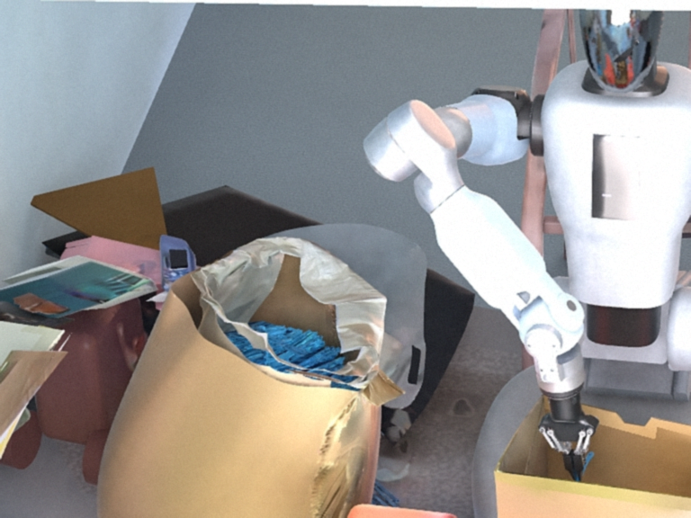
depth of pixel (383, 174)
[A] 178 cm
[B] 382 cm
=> B
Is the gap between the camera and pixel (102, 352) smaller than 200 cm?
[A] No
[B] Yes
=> A
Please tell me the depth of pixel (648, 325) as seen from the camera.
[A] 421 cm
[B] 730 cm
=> A
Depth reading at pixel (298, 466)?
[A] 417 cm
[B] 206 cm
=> A
